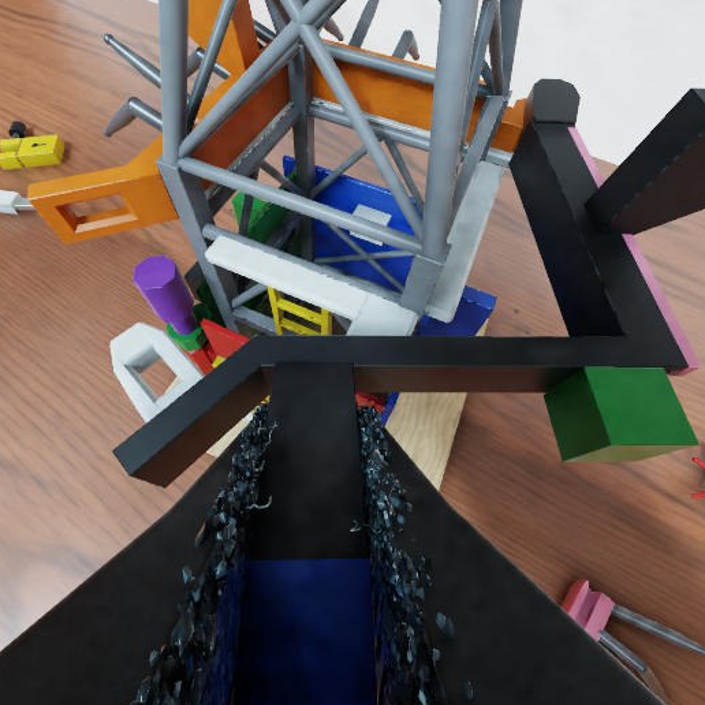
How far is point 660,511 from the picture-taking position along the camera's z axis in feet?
0.913

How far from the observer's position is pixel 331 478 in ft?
0.229

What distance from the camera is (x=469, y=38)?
6.4 cm

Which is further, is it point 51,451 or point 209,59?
point 51,451

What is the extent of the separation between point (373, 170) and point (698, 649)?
41.6cm

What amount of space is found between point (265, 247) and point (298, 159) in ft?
0.292

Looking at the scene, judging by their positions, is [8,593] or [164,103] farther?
[8,593]

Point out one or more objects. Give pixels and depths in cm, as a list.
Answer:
- purple peg (163, 286): 13.8 cm
- pink spiked bar (596, 604): 24.3 cm

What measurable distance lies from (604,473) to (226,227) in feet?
1.179

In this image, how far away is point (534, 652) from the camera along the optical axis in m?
0.037

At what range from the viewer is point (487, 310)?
0.181 metres

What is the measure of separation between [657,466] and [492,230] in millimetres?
227

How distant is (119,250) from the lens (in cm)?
33.6

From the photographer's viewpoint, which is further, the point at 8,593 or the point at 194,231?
the point at 8,593

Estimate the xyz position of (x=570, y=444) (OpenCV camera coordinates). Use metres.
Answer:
(0.053, 0.021, 0.102)

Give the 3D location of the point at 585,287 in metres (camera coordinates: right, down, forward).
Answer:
(0.066, -0.020, 0.113)

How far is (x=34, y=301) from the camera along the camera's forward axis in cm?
30.9

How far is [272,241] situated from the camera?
0.665 feet
